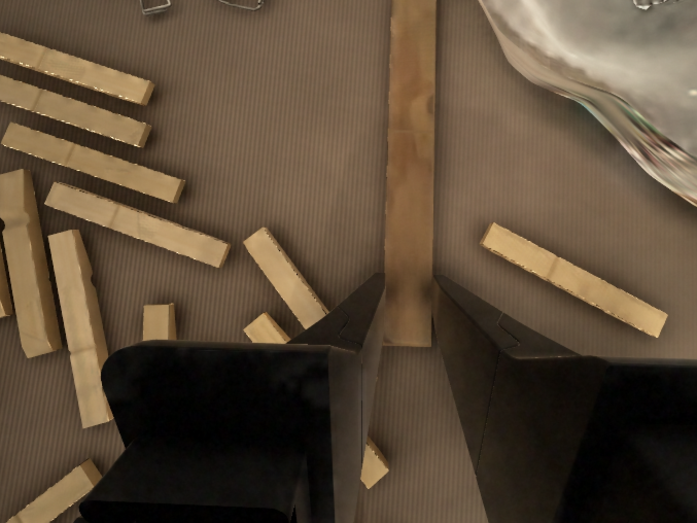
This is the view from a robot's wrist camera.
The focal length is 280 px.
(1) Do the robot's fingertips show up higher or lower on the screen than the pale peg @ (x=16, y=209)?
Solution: Lower.
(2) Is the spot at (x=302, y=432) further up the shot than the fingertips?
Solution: No.
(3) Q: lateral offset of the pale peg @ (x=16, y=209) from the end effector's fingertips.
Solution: 6.0 inches to the left.
